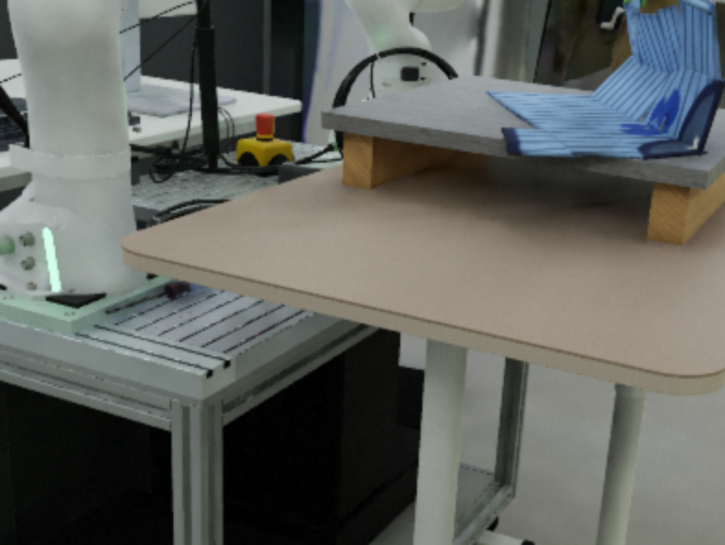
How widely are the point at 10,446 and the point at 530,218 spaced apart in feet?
3.73

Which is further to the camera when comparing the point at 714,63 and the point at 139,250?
the point at 714,63

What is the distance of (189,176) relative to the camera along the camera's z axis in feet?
6.47

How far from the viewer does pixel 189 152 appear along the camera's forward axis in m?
2.02

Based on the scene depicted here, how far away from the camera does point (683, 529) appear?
2.31 metres

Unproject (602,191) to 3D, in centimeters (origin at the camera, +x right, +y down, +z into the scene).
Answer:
(31.0, -10.5, 139.5)

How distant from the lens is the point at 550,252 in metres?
1.12

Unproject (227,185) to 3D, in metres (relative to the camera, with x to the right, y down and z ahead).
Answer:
(-0.231, -0.149, 1.924)

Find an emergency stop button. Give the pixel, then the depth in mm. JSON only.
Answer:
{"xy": [253, 156], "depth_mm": 1994}

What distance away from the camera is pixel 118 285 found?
1325 millimetres

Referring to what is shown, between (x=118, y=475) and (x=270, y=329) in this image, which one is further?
(x=118, y=475)

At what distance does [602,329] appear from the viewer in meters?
0.91

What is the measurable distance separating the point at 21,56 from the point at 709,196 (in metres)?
0.79

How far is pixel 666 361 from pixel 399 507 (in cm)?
126.9

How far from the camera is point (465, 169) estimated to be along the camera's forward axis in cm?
147.7

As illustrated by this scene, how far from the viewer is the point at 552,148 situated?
1172 mm

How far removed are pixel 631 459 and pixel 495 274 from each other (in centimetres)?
105.1

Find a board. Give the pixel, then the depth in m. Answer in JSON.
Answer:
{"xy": [403, 121], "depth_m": 1.288}

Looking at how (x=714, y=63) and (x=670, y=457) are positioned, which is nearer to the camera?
(x=714, y=63)
